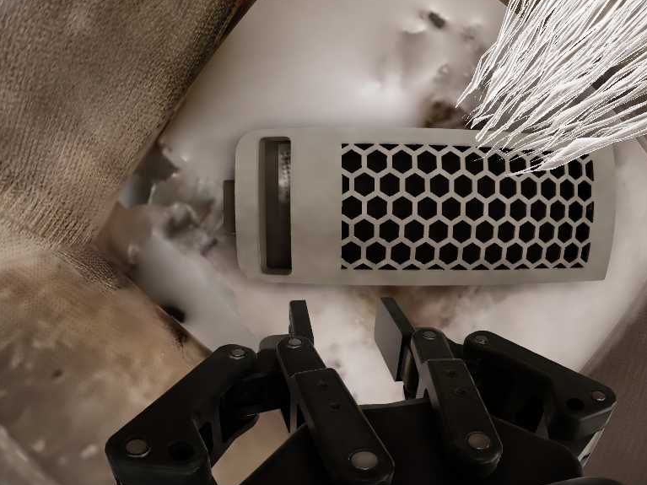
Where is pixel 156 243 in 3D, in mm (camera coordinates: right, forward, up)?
(-120, 251, -1)

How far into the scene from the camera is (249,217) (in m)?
0.220

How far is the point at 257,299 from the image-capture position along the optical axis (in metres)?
0.252

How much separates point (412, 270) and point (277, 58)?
16.0 centimetres

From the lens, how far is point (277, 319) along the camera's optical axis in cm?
25.3

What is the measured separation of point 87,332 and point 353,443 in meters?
0.193

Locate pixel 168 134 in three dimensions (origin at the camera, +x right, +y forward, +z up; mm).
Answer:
(-107, 238, 75)

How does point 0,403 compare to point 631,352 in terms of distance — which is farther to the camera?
point 631,352

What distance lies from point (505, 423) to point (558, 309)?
20.2cm

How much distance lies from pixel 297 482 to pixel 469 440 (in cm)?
3.6

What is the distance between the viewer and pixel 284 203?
0.233m

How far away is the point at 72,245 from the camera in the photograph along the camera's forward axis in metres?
0.233

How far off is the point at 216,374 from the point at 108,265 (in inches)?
8.02

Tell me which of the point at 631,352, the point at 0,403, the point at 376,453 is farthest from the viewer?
the point at 631,352

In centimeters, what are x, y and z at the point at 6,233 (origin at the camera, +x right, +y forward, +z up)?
(-18.6, 16.5, 0.3)

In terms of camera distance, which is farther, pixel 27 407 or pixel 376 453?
pixel 27 407

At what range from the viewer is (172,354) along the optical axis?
23.1 cm

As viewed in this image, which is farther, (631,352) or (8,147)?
(631,352)

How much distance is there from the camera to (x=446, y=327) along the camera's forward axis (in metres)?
0.245

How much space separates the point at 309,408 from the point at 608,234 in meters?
0.236

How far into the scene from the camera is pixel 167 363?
0.221 meters

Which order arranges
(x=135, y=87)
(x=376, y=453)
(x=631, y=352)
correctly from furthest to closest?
(x=631, y=352)
(x=135, y=87)
(x=376, y=453)

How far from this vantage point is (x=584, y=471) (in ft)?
0.593
